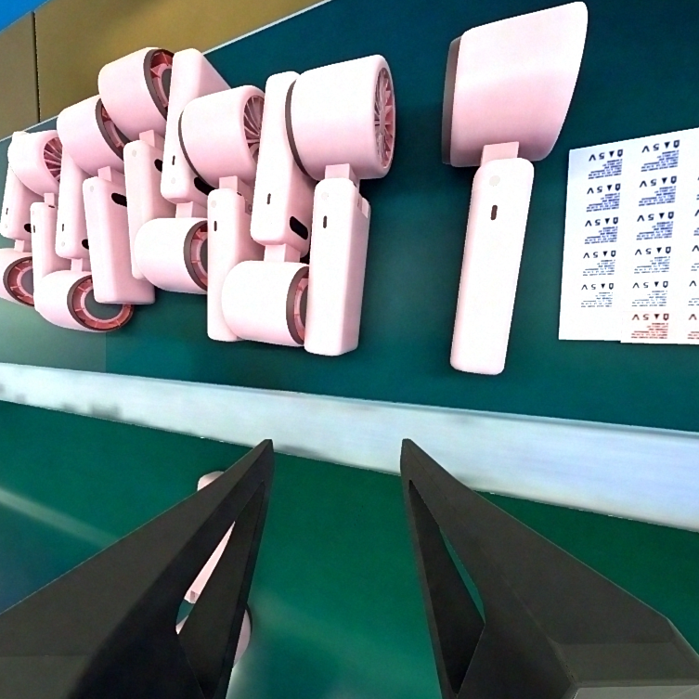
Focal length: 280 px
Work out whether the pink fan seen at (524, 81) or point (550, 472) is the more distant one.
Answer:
point (550, 472)
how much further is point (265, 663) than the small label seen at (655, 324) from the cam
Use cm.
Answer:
12.6 centimeters
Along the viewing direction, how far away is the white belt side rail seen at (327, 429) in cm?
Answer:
23.5 centimeters
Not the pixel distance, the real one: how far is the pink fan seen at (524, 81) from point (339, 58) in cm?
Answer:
16.0 centimeters
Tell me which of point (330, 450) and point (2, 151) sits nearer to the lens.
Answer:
point (330, 450)
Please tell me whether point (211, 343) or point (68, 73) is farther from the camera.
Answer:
point (68, 73)
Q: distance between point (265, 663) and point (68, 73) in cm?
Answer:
101.8 centimeters
